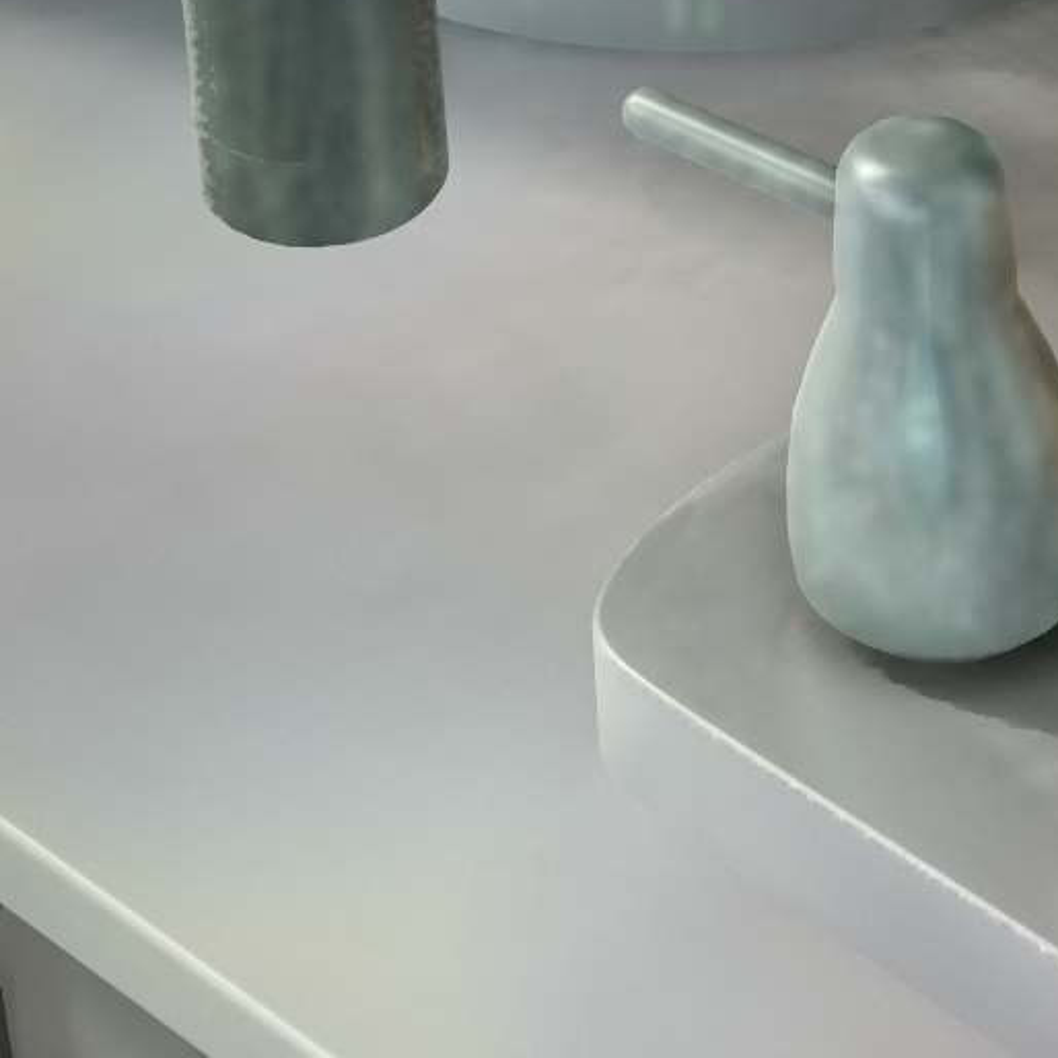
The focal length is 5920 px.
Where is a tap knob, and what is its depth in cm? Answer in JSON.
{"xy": [966, 416], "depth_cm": 51.4}
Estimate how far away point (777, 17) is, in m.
0.629
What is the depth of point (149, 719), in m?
0.553
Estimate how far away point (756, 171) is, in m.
0.520
